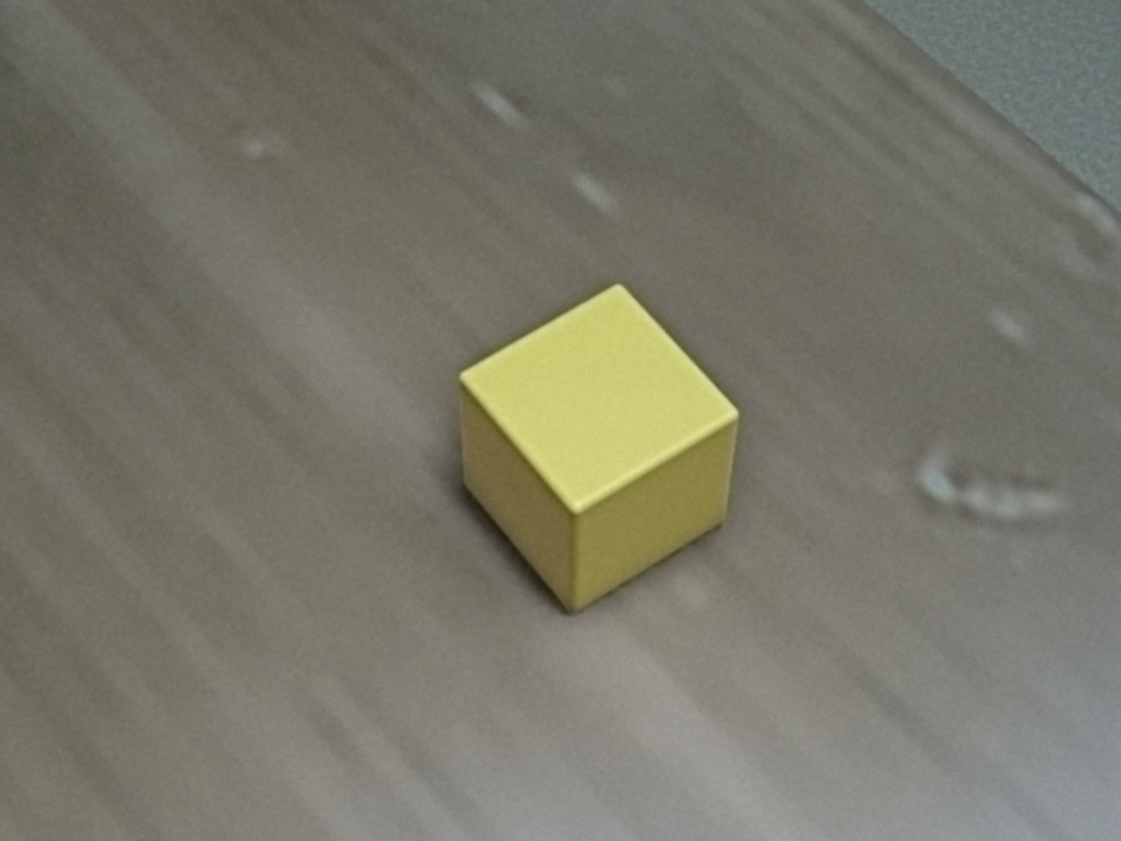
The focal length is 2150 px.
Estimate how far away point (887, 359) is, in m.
0.320
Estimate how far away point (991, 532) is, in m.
0.304
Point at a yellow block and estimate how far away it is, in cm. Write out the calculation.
Position in the image: (611, 459)
Edges: (530, 332), (667, 555)
Apparent size = sqrt((667 - 530)^2 + (555 - 332)^2) = 262 px
Physical size: about 3.7 cm
Distance = focal length * physical size / apparent size = 2150 * 3.7 / 262 = 30.4 cm
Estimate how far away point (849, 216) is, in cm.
33.4
